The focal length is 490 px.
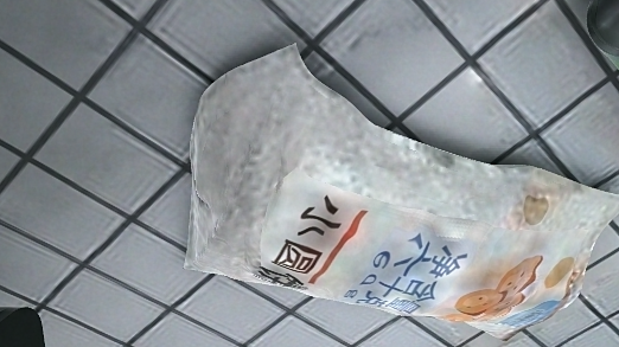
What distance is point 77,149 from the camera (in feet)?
0.681

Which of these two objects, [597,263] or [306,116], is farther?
[597,263]

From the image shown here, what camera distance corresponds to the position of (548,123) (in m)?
0.201

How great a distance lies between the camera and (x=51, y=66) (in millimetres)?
187

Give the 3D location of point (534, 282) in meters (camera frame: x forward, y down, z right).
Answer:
(0.212, 0.048, 0.099)

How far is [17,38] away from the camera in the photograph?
181mm

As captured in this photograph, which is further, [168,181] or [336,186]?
[168,181]

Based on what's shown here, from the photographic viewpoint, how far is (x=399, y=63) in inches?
7.28

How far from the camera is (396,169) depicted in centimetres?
18.5

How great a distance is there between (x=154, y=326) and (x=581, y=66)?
24.0 centimetres

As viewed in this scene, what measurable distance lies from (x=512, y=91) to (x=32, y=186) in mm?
202

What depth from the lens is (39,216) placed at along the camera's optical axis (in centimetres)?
22.7

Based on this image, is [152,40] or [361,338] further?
[361,338]

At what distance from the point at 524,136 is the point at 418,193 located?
2.30 inches

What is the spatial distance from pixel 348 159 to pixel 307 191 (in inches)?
0.73

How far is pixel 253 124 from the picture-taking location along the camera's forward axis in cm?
16.9

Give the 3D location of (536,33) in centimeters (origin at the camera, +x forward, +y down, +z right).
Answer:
(17.8, -5.3, 8.6)
